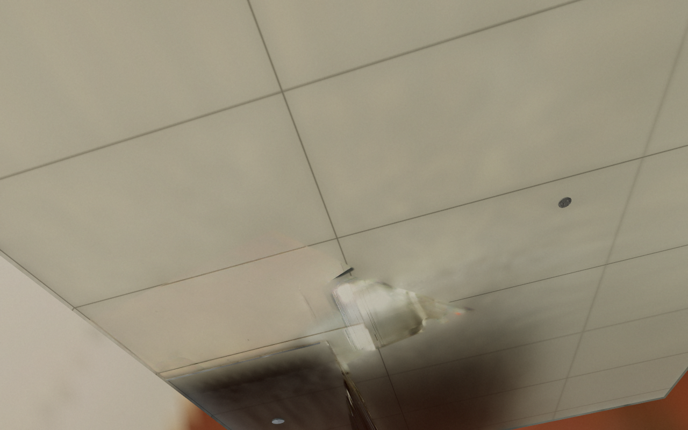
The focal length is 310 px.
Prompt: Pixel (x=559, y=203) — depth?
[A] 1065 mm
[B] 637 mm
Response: B

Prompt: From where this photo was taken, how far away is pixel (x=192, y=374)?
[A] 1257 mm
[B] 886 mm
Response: B

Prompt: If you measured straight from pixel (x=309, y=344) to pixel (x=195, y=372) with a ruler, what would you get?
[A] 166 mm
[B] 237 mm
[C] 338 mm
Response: C

